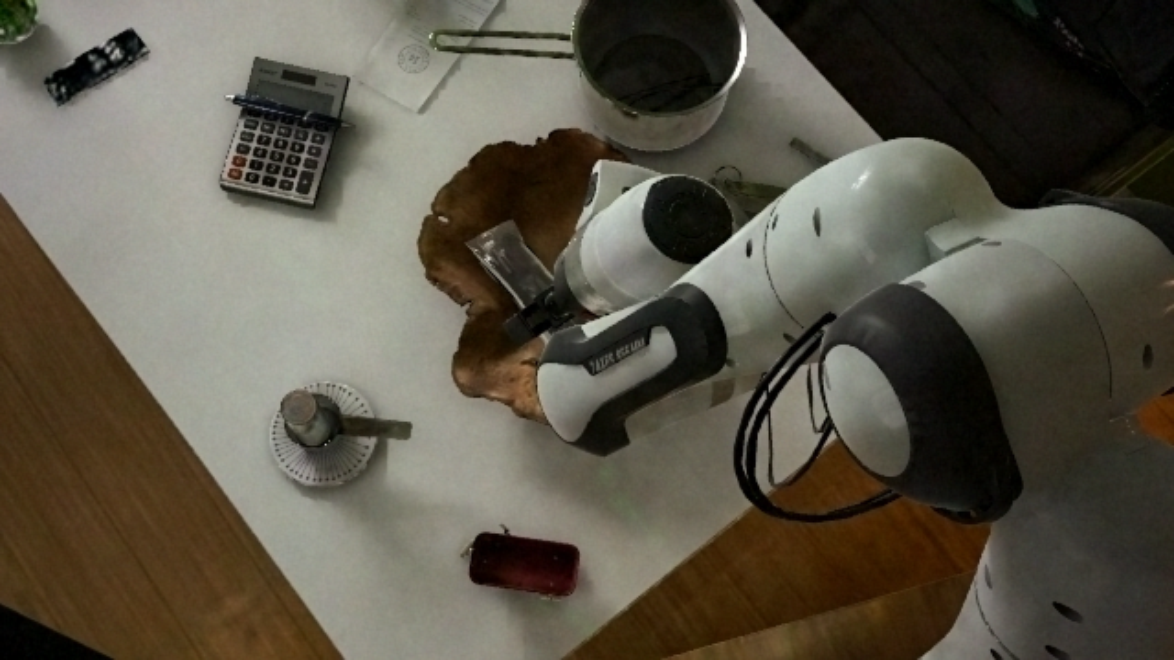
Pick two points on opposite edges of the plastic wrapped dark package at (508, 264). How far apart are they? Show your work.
True size: about 4.7 cm
Edge pixels: (491, 277), (530, 249)
Size in pixels = sqrt((530 - 491)^2 + (277 - 249)^2) = 48 px
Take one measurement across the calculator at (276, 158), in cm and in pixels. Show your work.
True size: about 10.2 cm
Edge pixels: (229, 148), (326, 169)
Size in pixels = sqrt((326 - 229)^2 + (169 - 148)^2) = 99 px
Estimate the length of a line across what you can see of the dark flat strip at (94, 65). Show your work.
True size: about 10.9 cm
Edge pixels: (49, 92), (140, 39)
Size in pixels = sqrt((140 - 49)^2 + (92 - 39)^2) = 105 px
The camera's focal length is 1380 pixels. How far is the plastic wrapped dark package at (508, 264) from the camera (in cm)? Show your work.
Depth = focal length * true size / size in pixels = 1380 * 4.7 / 48 = 135.1 cm
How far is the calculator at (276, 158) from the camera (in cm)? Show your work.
Depth = focal length * true size / size in pixels = 1380 * 10.2 / 99 = 142.2 cm
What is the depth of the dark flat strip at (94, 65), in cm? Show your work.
Depth = focal length * true size / size in pixels = 1380 * 10.9 / 105 = 143.3 cm
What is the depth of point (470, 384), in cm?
130.6
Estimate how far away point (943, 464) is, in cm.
63.4
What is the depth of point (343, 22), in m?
1.478
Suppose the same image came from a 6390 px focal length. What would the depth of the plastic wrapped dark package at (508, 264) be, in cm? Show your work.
Depth = focal length * true size / size in pixels = 6390 * 4.7 / 48 = 625.7 cm
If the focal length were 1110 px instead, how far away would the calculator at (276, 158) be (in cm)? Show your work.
Depth = focal length * true size / size in pixels = 1110 * 10.2 / 99 = 114.4 cm
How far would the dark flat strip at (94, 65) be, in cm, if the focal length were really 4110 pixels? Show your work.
Depth = focal length * true size / size in pixels = 4110 * 10.9 / 105 = 426.7 cm
